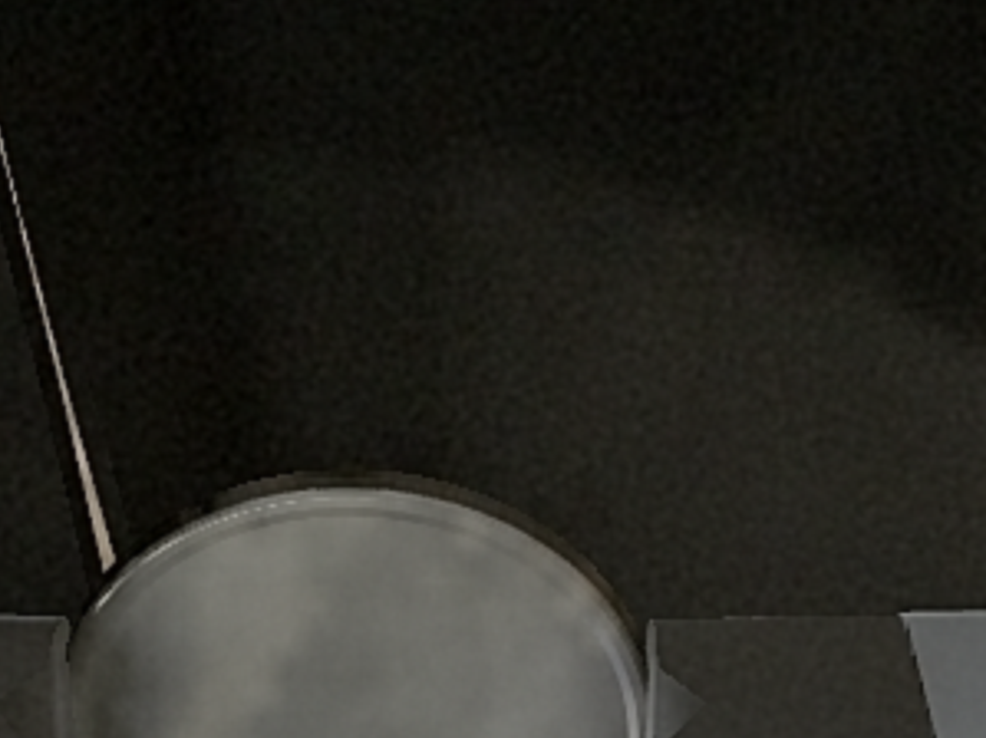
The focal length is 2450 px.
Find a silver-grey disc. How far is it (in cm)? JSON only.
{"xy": [440, 657], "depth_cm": 9.5}
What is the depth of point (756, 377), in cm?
12.4
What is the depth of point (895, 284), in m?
0.118
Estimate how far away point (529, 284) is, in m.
0.126
